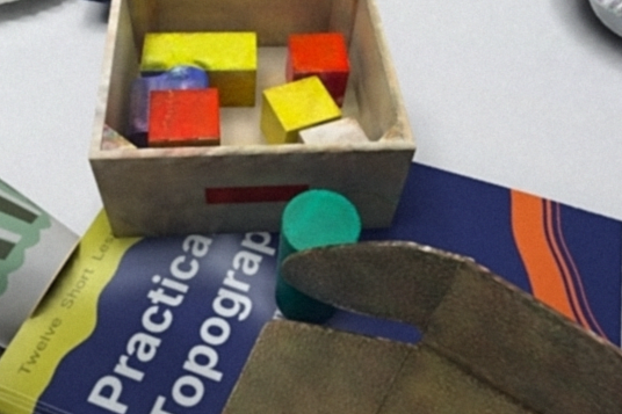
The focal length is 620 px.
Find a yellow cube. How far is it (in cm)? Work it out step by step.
Position in the image: (311, 95)
Endpoints: (260, 128), (327, 91)
Size in pixels = √((327 - 260)² + (128 - 91)²) = 77 px
True size ≈ 4.1 cm
Depth = focal length × true size / size in pixels = 620 × 4.1 / 77 = 33.0 cm
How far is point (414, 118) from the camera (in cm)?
40.4
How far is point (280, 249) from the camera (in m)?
0.236
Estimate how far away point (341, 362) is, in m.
0.164
